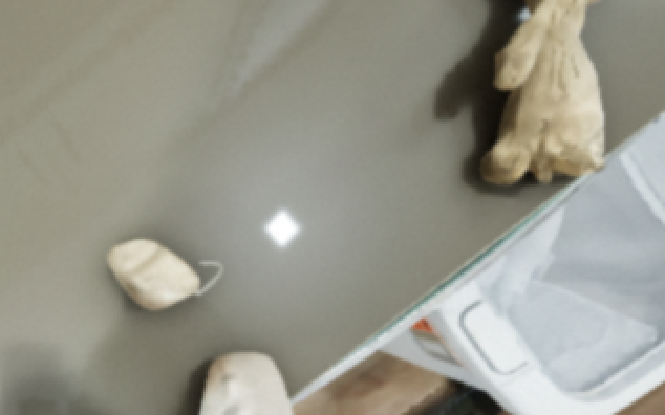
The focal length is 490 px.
camera-to-pixel 586,212 distance ... 94.6 cm.
measured depth of pixel 265,244 ... 17.6 cm.
nearer to lens (pixel 391,388 / the tan ginger root at 556,101) ... The tan ginger root at 556,101.
pixel 89,5 observed depth ... 16.4 cm.
pixel 617,298 depth estimate ... 83.9 cm.
pixel 53,294 depth value ... 14.4 cm.
the tan ginger root at 556,101 to pixel 265,244 straight line ... 9.5 cm.
range to pixel 105,84 ... 16.2 cm.
